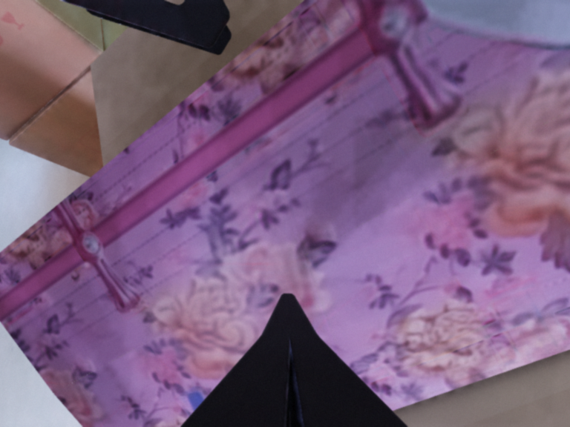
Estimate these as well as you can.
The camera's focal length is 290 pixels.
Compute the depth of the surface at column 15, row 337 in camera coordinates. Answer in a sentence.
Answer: The camera sees the surface at column 15, row 337 at a depth of 15.6 cm.
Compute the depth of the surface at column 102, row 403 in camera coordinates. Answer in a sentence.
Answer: The camera sees the surface at column 102, row 403 at a depth of 15.6 cm.
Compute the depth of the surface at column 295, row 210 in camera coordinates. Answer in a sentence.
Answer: The camera sees the surface at column 295, row 210 at a depth of 11.5 cm.
